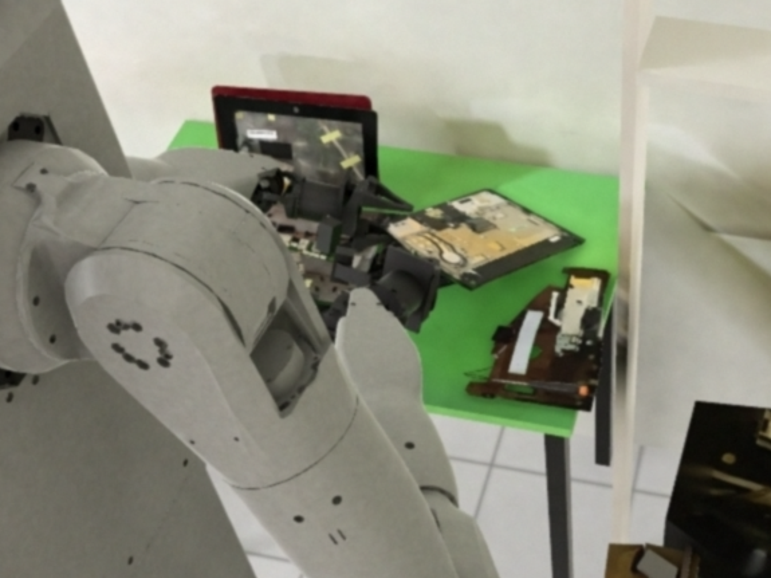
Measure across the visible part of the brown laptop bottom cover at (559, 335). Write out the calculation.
Real size ≈ 14.7 cm
Edges: (497, 327), (601, 341)
Size in the image = √((601 − 497)² + (341 − 327)²) = 105 px
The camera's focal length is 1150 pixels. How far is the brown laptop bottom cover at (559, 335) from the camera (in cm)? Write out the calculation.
Depth = focal length × real size / size in the image = 1150 × 14.7 / 105 = 161.0 cm
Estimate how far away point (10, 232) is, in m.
0.71
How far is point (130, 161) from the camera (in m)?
1.42
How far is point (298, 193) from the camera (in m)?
1.60
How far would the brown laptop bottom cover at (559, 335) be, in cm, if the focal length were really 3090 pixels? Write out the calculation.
Depth = focal length × real size / size in the image = 3090 × 14.7 / 105 = 432.6 cm
